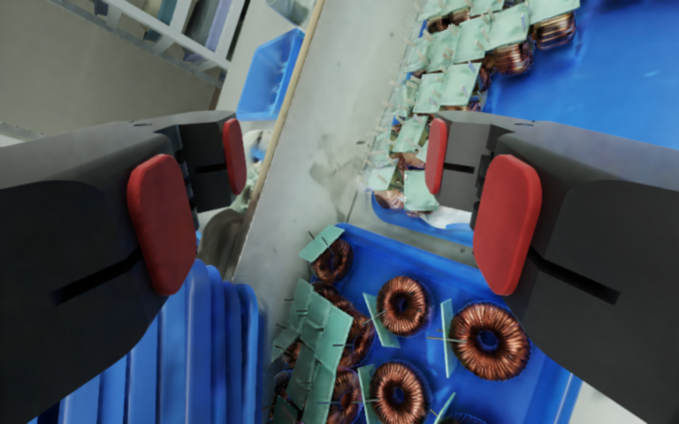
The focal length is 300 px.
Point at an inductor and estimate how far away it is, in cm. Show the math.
Pixel: (346, 329)
Edge pixels: (323, 364), (363, 313)
Apparent size = sqrt((363 - 323)^2 + (364 - 313)^2) = 65 px
True size: about 5.7 cm
Depth = focal length * true size / apparent size = 300 * 5.7 / 65 = 26.3 cm
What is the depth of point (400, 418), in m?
0.228
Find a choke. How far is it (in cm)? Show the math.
Pixel: (509, 39)
Edge pixels: (504, 9), (515, 74)
Apparent size = sqrt((515 - 504)^2 + (74 - 9)^2) = 66 px
True size: about 4.9 cm
Depth = focal length * true size / apparent size = 300 * 4.9 / 66 = 22.3 cm
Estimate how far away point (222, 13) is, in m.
1.532
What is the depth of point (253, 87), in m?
0.591
